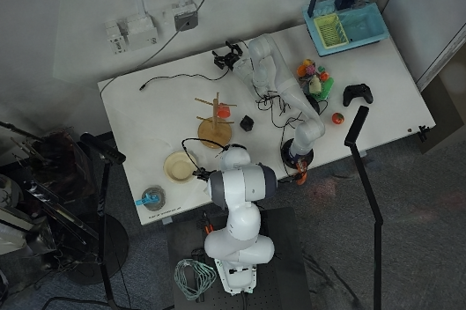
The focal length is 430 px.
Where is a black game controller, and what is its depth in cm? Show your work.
Location: (346, 99)
Opposite edges: (342, 96), (371, 93)
Apparent span = sqrt((371 - 342)^2 + (96 - 93)^2) = 29 px
Real span: about 14.7 cm
Distance from the camera = focal length * real span / apparent span = 430 * 14.7 / 29 = 218.0 cm
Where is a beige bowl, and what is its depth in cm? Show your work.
Location: (184, 170)
Opposite edges: (180, 151), (180, 184)
Apparent span = 184 - 151 = 33 px
Real span: about 15.7 cm
Distance from the camera = focal length * real span / apparent span = 430 * 15.7 / 33 = 204.6 cm
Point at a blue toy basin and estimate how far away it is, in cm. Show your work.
Location: (365, 20)
Opposite edges: (307, 30), (379, 11)
Apparent span = sqrt((379 - 307)^2 + (30 - 11)^2) = 74 px
Real span: about 40.0 cm
Distance from the camera = focal length * real span / apparent span = 430 * 40.0 / 74 = 232.4 cm
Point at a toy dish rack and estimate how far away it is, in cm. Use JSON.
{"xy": [318, 25], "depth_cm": 224.2}
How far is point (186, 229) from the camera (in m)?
1.967
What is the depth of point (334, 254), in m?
2.737
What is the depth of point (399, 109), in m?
2.214
